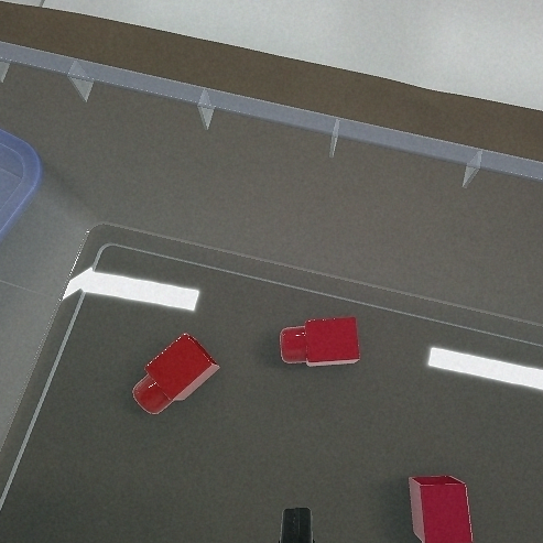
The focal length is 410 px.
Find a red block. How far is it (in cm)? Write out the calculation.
Location: (436, 503)
Edge pixels: (413, 528), (470, 523)
Size in the image = √((470 − 413)² + (528 − 523)²) = 57 px
True size ≈ 4.0 cm
Distance = focal length × true size ÷ size in the image = 410 × 4.0 ÷ 57 = 28.8 cm
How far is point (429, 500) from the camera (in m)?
0.271
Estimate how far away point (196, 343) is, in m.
0.324
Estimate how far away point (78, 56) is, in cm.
39.4
